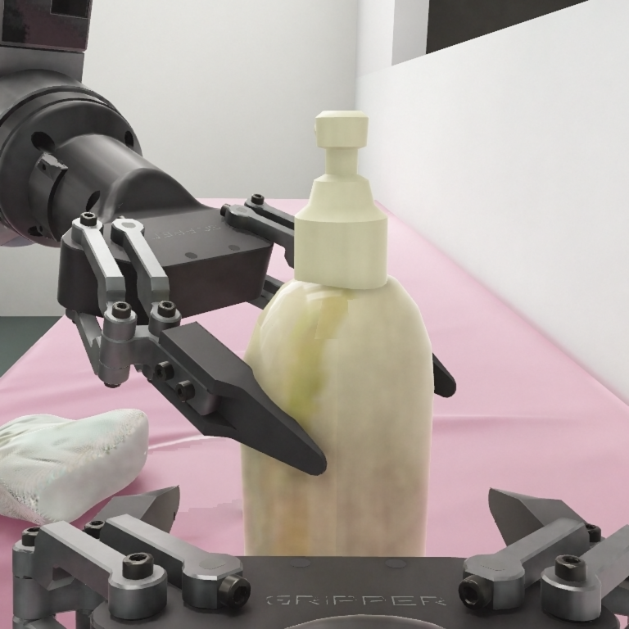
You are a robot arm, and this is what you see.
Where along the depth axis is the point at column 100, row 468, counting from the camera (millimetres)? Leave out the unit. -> 561
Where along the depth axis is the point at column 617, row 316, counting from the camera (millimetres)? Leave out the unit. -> 817
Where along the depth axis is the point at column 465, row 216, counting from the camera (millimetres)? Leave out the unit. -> 1432
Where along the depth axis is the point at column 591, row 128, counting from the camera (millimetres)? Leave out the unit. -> 877
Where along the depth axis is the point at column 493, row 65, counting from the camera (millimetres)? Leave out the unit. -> 1252
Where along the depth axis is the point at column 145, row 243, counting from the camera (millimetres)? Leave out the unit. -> 211
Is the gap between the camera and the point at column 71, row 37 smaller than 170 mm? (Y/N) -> N
